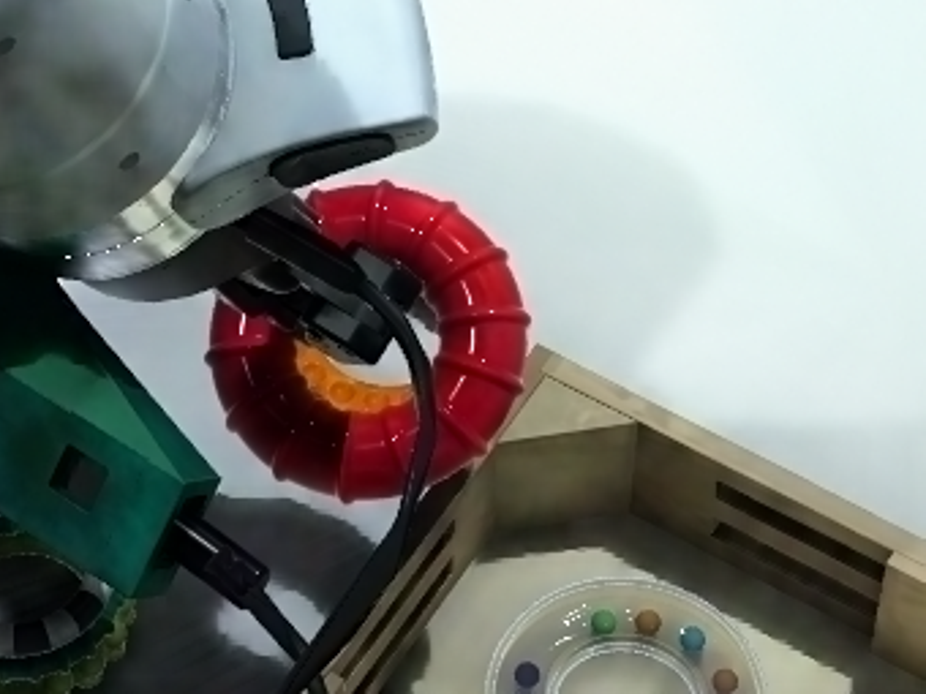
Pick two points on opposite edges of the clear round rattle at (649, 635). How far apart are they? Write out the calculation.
Physical size ≈ 7.1 cm
Edge pixels: (504, 635), (743, 635)
Apparent size = 743 − 504 = 239 px
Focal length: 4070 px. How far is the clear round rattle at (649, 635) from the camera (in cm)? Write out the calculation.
Depth = focal length × physical size / apparent size = 4070 × 7.1 / 239 = 120.9 cm
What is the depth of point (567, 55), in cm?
139.5
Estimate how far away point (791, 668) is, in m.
1.235
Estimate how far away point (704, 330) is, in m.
1.319
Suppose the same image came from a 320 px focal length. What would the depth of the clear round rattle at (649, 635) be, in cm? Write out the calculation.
Depth = focal length × physical size / apparent size = 320 × 7.1 / 239 = 9.5 cm
